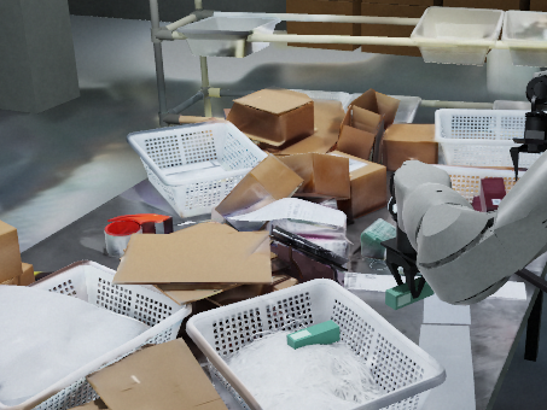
(1) Point column 41, row 328: less than 3 meters from camera? Answer yes or no.
Solution: yes
(2) The narrow green box at column 393, row 299: less than 2.5 meters from camera? Answer yes or no.
Solution: yes
(3) The white basket at column 505, row 146: less than 4 meters from camera? Answer yes or no.
Solution: yes
(4) The brown carton at column 320, row 168: less than 5 meters from camera? Answer yes or no.
Solution: yes
(5) Point column 415, row 253: less than 1 meter from camera? Answer yes or no.
Solution: no
(6) Point column 420, row 146: less than 3 meters from camera? Answer yes or no.
Solution: yes
(7) Which is nearest the camera out of point column 370, row 338 and point column 30, row 249?
Solution: point column 370, row 338
(8) Estimate how far from the lens point column 388, row 176 is. Give it in m. No need to be exact.
Solution: 2.5 meters
